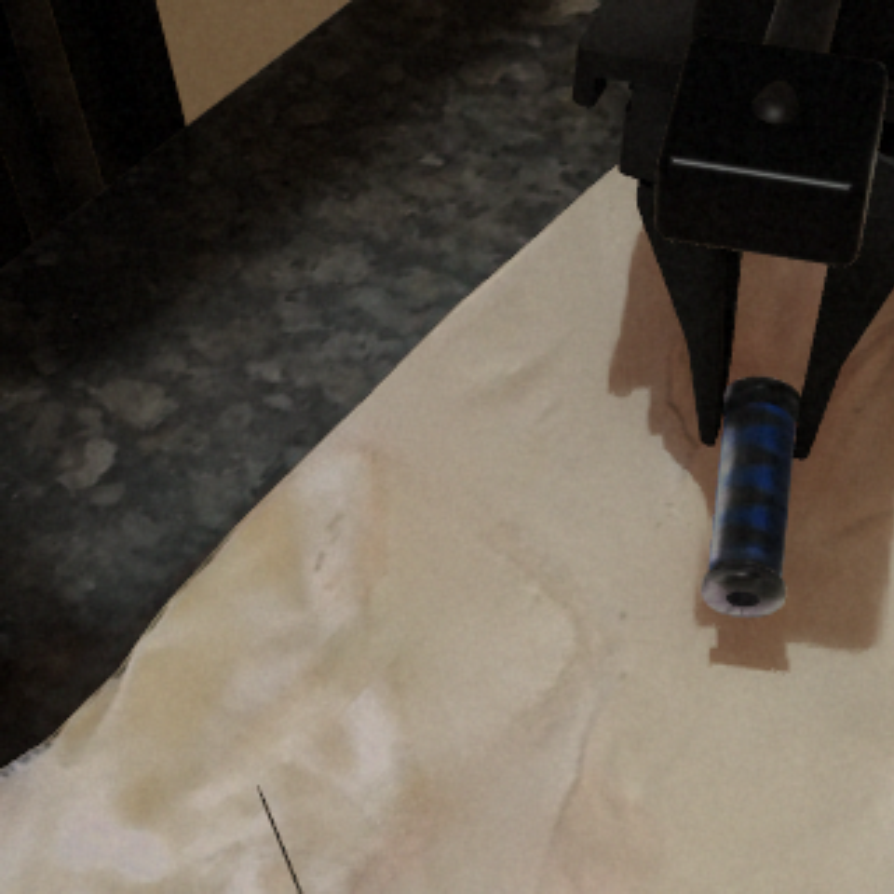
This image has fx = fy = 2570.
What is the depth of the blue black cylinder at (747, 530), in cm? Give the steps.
Real size ≈ 6.1 cm
Edge pixels: (740, 617), (760, 377)
Size in pixels = √((760 − 740)² + (617 − 377)²) = 241 px
Distance from the camera = focal length × real size / size in pixels = 2570 × 6.1 / 241 = 65.0 cm
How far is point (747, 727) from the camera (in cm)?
63.9
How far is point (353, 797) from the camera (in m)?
0.626
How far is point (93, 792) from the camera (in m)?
0.628
